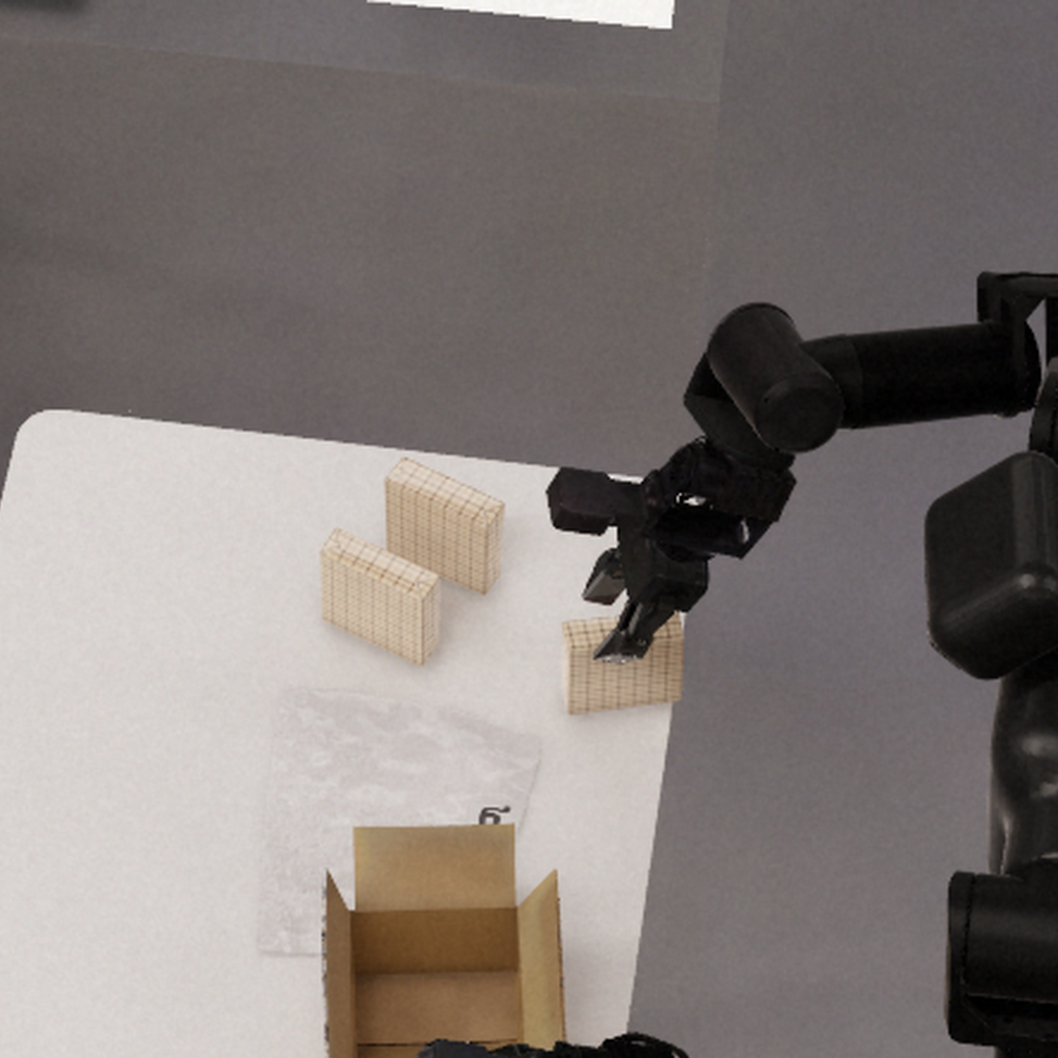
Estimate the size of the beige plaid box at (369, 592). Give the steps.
Real size ≈ 11.2 cm
Edge pixels: (319, 568), (438, 625)
Size in the image = √((438 − 319)² + (625 − 568)²) = 132 px
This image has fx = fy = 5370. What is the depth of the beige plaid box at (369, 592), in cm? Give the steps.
Distance = focal length × real size ÷ size in the image = 5370 × 11.2 ÷ 132 = 455.6 cm
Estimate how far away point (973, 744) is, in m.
5.523
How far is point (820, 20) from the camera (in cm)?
609.1
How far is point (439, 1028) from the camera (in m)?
4.374
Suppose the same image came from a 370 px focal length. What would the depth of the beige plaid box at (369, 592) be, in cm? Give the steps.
Distance = focal length × real size ÷ size in the image = 370 × 11.2 ÷ 132 = 31.4 cm
